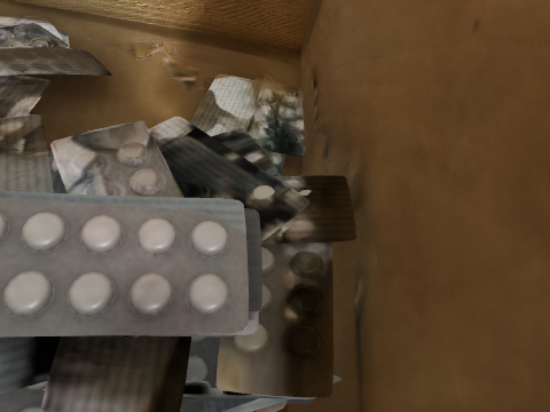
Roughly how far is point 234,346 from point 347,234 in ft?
0.170

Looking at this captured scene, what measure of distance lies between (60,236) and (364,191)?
11.1 cm

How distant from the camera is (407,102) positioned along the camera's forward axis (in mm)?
156

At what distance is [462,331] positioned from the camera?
0.103 m

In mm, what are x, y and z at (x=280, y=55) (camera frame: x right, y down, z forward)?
(4, -115, 366)

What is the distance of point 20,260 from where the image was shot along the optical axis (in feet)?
0.380

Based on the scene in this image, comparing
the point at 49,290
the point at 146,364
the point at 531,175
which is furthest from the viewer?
the point at 146,364

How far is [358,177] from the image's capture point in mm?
197

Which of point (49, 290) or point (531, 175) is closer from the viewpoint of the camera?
point (531, 175)

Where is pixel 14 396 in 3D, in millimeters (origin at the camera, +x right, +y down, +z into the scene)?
(-78, 57, 147)

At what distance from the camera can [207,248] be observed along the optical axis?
12.3 cm

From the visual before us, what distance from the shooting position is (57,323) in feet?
0.356

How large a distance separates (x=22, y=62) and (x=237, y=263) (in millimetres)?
212

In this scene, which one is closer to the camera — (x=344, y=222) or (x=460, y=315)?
(x=460, y=315)

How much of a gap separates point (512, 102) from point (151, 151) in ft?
0.402

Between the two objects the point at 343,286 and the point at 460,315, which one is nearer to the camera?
the point at 460,315

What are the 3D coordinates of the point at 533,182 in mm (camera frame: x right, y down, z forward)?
(47, -4, 86)

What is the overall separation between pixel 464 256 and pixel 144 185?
10.5cm

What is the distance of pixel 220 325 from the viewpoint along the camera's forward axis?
0.113 metres

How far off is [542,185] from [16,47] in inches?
11.40

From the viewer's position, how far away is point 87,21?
34.8cm

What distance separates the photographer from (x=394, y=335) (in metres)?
0.139

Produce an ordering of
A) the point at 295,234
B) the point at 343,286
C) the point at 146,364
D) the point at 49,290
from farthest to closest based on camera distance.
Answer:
the point at 343,286
the point at 295,234
the point at 146,364
the point at 49,290
